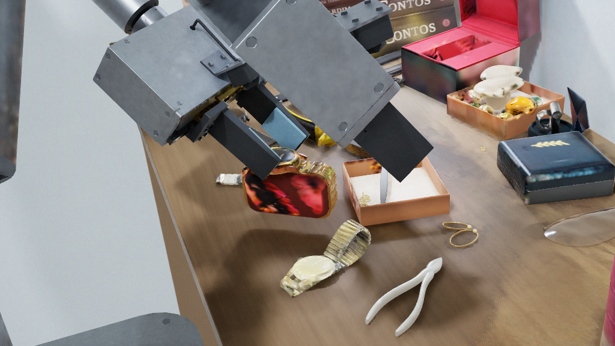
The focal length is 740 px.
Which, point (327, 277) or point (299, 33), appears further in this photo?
point (327, 277)

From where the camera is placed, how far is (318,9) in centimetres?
34.2

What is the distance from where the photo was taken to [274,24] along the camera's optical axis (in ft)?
1.108

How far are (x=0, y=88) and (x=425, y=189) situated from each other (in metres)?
0.503

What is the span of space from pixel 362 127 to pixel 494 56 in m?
0.557

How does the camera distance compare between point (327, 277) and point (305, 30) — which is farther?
point (327, 277)

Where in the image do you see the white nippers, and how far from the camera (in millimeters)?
[388, 296], 590 millimeters

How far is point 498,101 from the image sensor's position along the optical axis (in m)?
0.838

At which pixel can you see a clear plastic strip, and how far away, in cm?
[589,222], 65.9 cm

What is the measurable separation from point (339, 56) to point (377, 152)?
0.100m

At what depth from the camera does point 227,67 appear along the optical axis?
635 millimetres

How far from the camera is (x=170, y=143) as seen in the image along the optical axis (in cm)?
61.9

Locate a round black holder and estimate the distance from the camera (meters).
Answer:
[539,127], 0.776 meters

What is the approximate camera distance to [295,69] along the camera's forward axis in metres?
0.352

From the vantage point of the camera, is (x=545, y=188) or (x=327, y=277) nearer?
(x=327, y=277)

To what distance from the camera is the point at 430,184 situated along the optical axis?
0.739 m

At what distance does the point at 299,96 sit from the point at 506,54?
59.7 centimetres

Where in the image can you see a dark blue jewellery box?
[531, 169]

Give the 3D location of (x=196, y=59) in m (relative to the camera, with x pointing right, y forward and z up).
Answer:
(-0.096, 0.641, 0.099)

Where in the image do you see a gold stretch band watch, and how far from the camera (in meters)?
[305, 270], 0.612 meters

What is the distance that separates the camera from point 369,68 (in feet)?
1.202

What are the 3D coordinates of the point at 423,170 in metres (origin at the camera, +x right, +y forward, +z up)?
(0.120, 0.762, 0.002)
